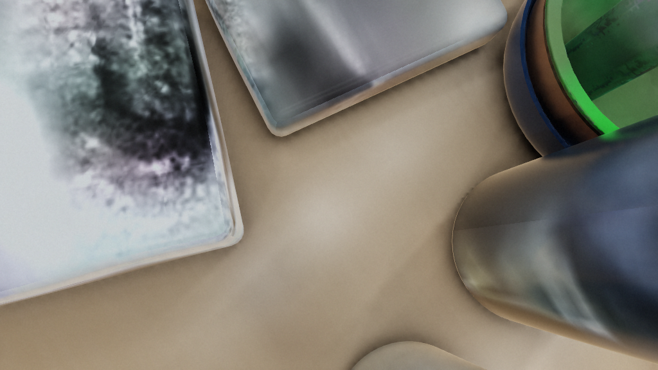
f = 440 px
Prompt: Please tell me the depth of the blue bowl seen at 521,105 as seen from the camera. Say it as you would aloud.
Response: ten inches

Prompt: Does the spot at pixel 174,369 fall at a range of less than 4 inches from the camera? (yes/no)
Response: no

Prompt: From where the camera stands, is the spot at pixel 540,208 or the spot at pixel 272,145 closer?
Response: the spot at pixel 540,208

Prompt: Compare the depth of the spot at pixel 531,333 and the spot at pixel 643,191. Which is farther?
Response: the spot at pixel 531,333

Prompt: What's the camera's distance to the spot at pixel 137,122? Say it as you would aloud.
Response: seven inches

